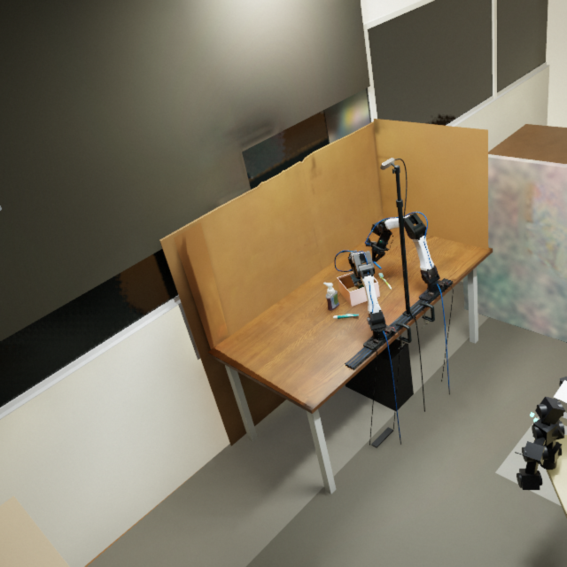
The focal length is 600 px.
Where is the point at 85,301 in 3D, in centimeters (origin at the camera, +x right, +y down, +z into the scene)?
(-94.4, 8.7, 284.3)

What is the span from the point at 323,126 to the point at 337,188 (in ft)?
1.297

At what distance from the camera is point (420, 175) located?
149.66 inches

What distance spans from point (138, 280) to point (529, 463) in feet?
6.416

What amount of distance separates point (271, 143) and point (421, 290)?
3.985 ft

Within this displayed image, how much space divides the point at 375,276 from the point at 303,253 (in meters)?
0.469

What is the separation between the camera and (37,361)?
2.757 m

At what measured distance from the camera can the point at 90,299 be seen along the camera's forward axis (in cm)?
286.0

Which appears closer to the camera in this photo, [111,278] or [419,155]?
[111,278]

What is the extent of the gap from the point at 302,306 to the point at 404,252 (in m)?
0.786

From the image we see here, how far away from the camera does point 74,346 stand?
9.414ft

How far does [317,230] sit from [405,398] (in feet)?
3.911

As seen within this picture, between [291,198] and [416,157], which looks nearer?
[291,198]

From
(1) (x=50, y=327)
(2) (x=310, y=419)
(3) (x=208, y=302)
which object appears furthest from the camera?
(3) (x=208, y=302)

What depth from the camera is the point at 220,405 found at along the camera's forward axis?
358.6 centimetres

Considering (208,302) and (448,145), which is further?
(448,145)

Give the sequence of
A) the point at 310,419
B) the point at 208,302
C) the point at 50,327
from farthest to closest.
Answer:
the point at 208,302, the point at 310,419, the point at 50,327

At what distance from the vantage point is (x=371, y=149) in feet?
12.848

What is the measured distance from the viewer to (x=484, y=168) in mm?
3449

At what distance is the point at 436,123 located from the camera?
175.47 inches

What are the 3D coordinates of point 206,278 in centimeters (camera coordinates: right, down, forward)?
(-41.6, -2.6, 323.8)

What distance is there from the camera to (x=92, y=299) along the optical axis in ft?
9.400

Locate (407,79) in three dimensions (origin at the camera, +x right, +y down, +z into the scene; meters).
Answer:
(0.844, -1.395, 4.073)
